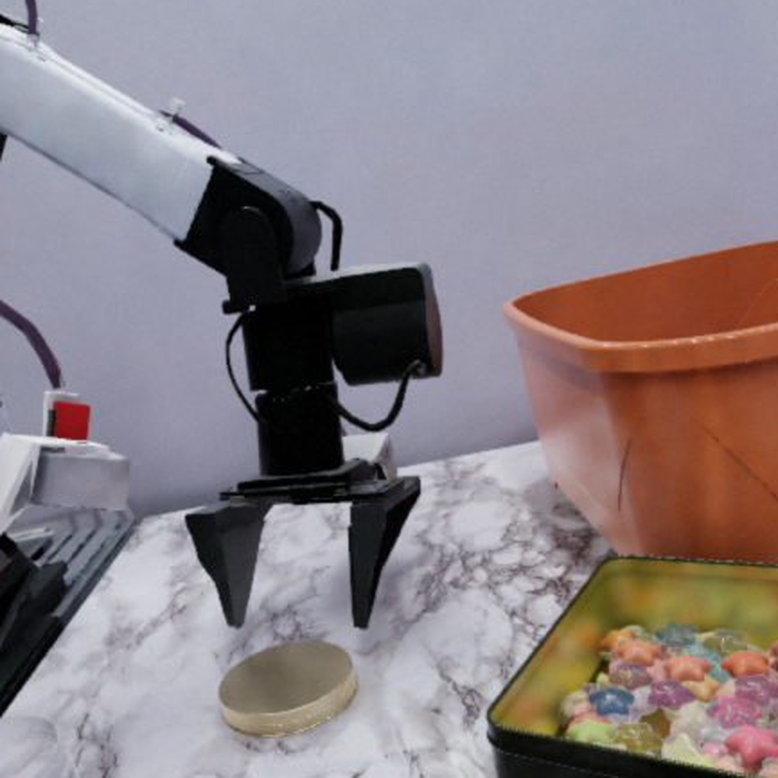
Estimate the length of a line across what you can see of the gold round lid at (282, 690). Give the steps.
Physical span ≈ 8.1 cm
Edges: (221, 711), (353, 667)
Span in pixels = sqrt((353 - 221)^2 + (711 - 667)^2) = 139 px
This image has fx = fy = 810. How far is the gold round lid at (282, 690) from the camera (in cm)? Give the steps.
Distance from the camera = focal length * physical span / span in pixels = 810 * 8.1 / 139 = 47.2 cm
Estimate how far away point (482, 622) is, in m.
0.53
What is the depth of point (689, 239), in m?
0.84
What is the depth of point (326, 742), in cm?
43.8
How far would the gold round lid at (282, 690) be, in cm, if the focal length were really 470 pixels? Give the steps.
Distance from the camera = focal length * physical span / span in pixels = 470 * 8.1 / 139 = 27.4 cm
